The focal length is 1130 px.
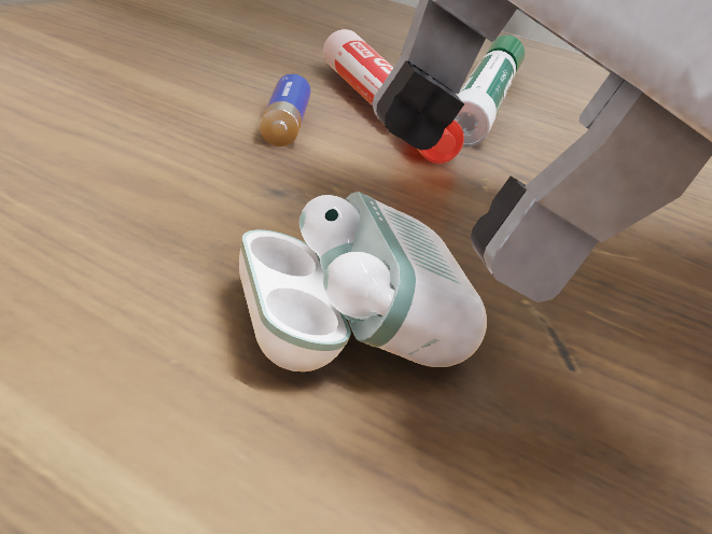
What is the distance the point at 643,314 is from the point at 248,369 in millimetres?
112

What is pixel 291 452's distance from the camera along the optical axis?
0.771 ft

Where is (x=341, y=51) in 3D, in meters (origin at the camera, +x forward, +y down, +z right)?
(0.481, -0.091, -0.006)

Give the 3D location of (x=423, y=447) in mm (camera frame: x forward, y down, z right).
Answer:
(240, 38, 14)

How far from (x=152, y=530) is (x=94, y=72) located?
298 mm

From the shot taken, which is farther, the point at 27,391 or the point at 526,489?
the point at 27,391

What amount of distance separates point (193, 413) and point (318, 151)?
17.7cm

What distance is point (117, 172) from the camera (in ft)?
1.217

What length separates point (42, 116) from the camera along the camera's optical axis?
1.362ft

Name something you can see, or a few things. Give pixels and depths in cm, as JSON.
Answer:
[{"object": "red marker", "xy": [341, 57], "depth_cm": 47.8}, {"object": "white earbud", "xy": [336, 214], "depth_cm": 28.4}, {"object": "blue aa battery", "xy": [295, 87], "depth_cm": 42.8}]

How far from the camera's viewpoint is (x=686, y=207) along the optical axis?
38.4 cm

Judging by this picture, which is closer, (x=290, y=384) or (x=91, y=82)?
(x=290, y=384)

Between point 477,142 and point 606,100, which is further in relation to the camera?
point 477,142

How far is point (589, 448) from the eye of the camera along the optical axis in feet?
0.800

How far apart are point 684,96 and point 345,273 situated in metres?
0.097

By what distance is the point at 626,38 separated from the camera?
201 millimetres

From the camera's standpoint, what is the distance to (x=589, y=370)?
27.5 cm

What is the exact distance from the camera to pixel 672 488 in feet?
0.762
